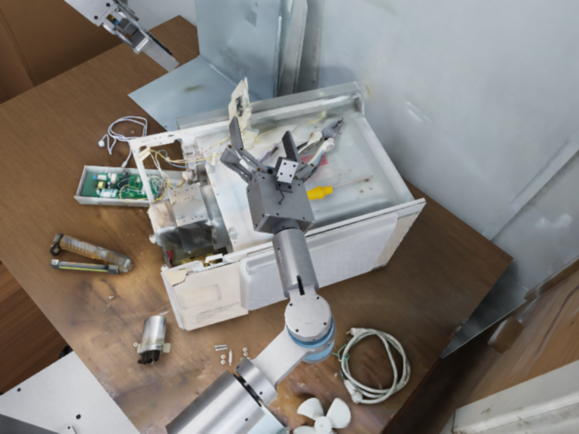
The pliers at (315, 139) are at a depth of 89.2cm.
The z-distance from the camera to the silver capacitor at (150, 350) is 90.8cm.
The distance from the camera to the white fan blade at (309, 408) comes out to 89.3cm.
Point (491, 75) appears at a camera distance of 90.7cm.
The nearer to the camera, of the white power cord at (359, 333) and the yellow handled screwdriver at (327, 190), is the yellow handled screwdriver.
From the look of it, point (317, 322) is 54.4cm from the camera.
